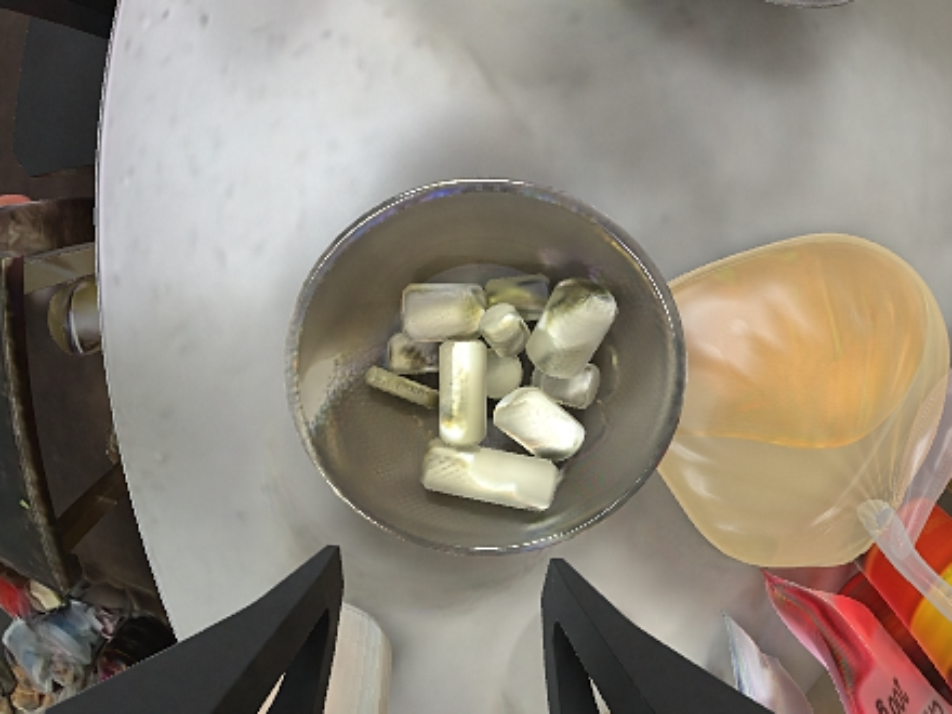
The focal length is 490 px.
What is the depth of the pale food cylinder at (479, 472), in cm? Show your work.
True size ≈ 5.4 cm
Opposite edges: (421, 461), (555, 488)
Size in pixels = sqrt((555 - 421)^2 + (488 - 461)^2) = 137 px
Depth = focal length * true size / size in pixels = 490 * 5.4 / 137 = 19.3 cm
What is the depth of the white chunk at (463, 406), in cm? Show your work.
True size ≈ 4.1 cm
Opposite edges: (463, 340), (463, 445)
Size in pixels = 445 - 340 = 105 px
Depth = focal length * true size / size in pixels = 490 * 4.1 / 105 = 19.1 cm
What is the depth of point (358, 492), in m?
0.192
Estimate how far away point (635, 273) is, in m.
0.160
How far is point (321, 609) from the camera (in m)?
0.088
